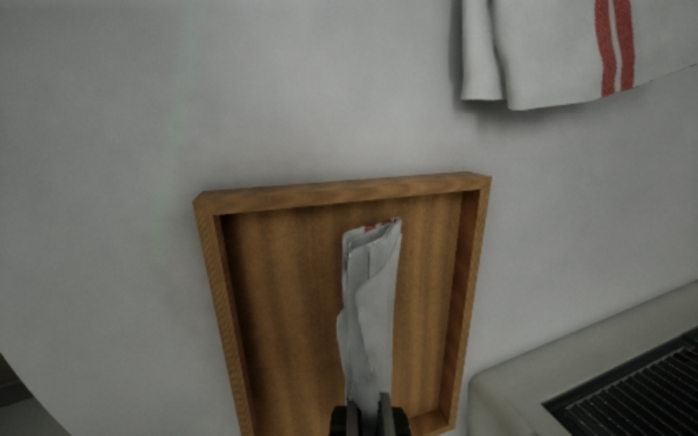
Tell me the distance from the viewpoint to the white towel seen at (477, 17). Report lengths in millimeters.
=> about 152 millimetres
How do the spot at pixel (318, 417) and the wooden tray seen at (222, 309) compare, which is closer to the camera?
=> the wooden tray seen at (222, 309)
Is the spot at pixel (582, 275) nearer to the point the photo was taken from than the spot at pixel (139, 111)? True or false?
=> false
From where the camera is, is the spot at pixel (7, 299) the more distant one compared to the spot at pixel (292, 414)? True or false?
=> false
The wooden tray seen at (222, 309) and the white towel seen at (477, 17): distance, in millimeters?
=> about 218 millimetres
